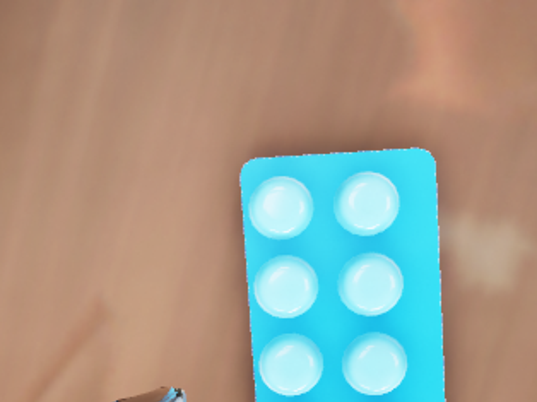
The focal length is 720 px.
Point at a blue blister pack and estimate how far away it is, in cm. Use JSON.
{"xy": [342, 221], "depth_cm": 15.2}
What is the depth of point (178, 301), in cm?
16.0
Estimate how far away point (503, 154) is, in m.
0.15
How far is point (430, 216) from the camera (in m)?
0.15
